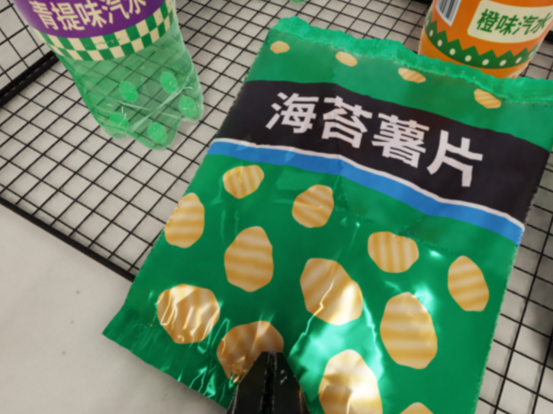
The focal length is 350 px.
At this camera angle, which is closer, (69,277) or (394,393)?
(394,393)

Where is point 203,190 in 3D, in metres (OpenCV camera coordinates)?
(-0.031, -0.006, 0.150)

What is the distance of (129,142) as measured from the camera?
0.202m

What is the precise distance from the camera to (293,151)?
14.6cm

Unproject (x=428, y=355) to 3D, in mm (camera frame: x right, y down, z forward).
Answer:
(53, 52, 114)

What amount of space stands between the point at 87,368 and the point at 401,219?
0.461ft

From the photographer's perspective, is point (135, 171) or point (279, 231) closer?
point (279, 231)

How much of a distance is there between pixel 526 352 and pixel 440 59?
14.8 cm

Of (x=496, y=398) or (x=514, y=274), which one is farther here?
(x=514, y=274)

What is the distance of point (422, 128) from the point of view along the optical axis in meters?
0.146

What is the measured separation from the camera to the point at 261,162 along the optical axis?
149 mm

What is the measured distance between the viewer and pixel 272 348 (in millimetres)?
120

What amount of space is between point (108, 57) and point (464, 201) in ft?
0.486

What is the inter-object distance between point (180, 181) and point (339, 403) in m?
0.131

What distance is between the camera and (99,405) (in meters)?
0.133

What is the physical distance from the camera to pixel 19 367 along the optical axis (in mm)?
142

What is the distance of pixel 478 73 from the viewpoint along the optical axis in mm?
175
